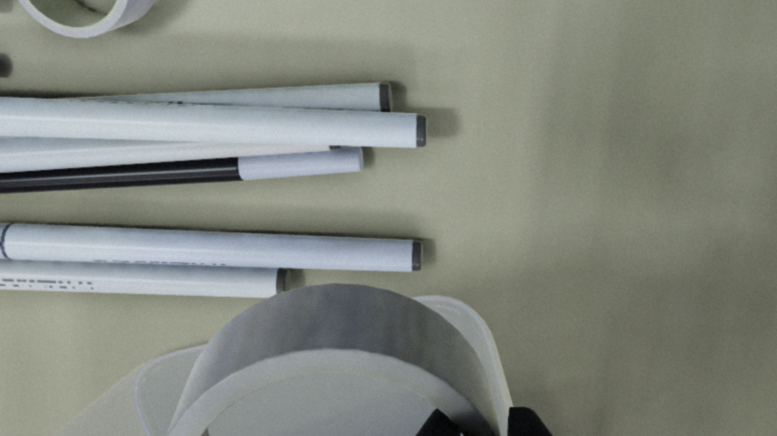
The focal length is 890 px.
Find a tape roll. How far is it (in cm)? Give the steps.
Location: (328, 328)
Edges: (193, 364), (482, 364)
Apparent size = 482 − 193 = 289 px
True size ≈ 3.7 cm
Distance = focal length × true size ÷ apparent size = 890 × 3.7 ÷ 289 = 11.4 cm
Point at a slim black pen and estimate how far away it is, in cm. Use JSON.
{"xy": [71, 177], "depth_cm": 29.4}
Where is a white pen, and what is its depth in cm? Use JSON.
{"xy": [407, 256], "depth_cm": 29.6}
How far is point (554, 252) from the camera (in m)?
0.306
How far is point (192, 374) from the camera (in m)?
0.114
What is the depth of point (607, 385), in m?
0.321
